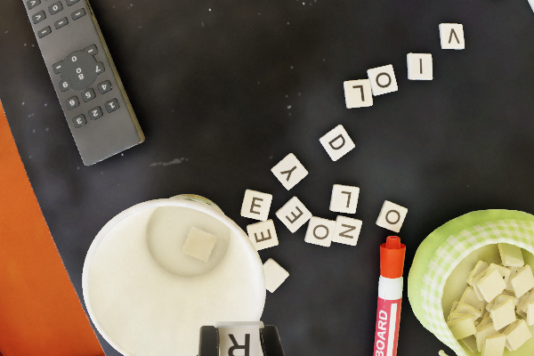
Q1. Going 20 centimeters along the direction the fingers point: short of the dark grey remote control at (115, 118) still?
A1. No

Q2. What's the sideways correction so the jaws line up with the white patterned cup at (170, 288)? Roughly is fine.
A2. 4 centimeters to the left

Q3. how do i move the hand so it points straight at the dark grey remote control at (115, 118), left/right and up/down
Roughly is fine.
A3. 7 centimeters to the left / 9 centimeters up

